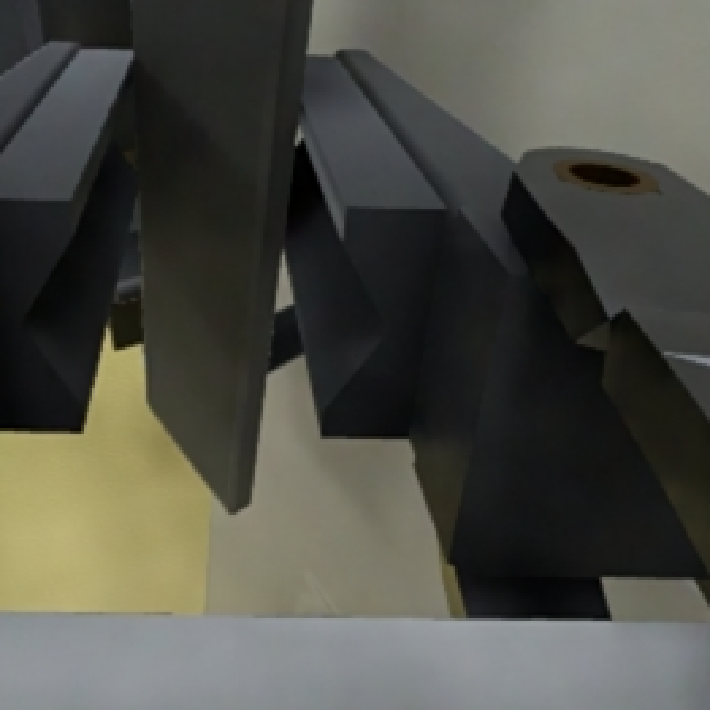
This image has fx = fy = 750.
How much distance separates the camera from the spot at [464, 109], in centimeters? 10.1
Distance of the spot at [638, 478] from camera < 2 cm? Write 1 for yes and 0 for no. 0
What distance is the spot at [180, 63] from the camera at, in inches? 3.3
